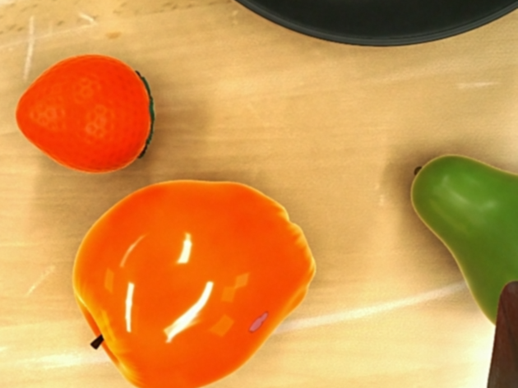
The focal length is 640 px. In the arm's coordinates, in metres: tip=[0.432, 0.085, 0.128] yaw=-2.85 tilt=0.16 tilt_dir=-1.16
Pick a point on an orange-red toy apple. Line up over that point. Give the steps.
Orange-red toy apple: pixel (234, 247)
Spot straight below the gripper: (210, 238)
Offset right in the picture ≈ 0.007 m
Offset up in the picture ≈ -0.003 m
Picture right, in the arm's axes = (cos(yaw), sin(yaw)) = (cos(-2.85), sin(-2.85)) = (-0.958, -0.287)
Picture up, in the arm's axes = (-sin(yaw), cos(yaw)) = (0.287, -0.958)
Move = offset right × picture right + offset up × picture up = 0.007 × (-0.958, -0.287) + (-0.003) × (0.287, -0.958) = (-0.008, 0.001) m
Goal = tip + move = (0.432, 0.085) + (-0.008, 0.001) = (0.424, 0.086) m
Length of the move = √((-0.008)² + 0.001²) = 0.008 m
Lined up to begin with (within 0.02 m)? 0.008 < 0.02, so yes
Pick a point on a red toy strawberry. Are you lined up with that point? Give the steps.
Red toy strawberry: pixel (79, 111)
Spot straight below the gripper: (210, 238)
Offset right in the picture ≈ -0.048 m
Offset up in the picture ≈ 0.043 m
Picture right, in the arm's axes = (cos(yaw), sin(yaw)) = (cos(-2.85), sin(-2.85)) = (-0.958, -0.287)
Picture up, in the arm's axes = (-sin(yaw), cos(yaw)) = (0.287, -0.958)
Move = offset right × picture right + offset up × picture up = -0.048 × (-0.958, -0.287) + 0.043 × (0.287, -0.958) = (0.058, -0.027) m
Goal = tip + move = (0.432, 0.085) + (0.058, -0.027) = (0.490, 0.058) m
Length of the move = √(0.058² + (-0.027)²) = 0.064 m
Lined up (within 0.02 m)? 0.064 ≥ 0.02, so no
